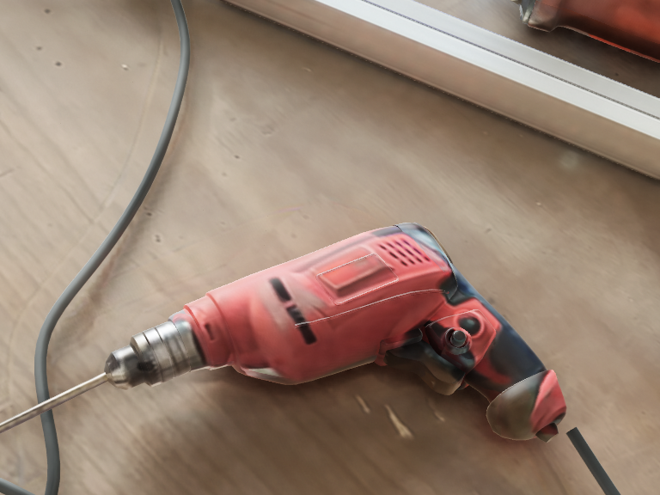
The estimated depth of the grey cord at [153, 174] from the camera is 31.2 inches.
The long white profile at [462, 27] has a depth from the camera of 33.3 inches.
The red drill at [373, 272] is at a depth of 27.6 inches.
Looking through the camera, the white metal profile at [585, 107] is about 32.0 inches away.
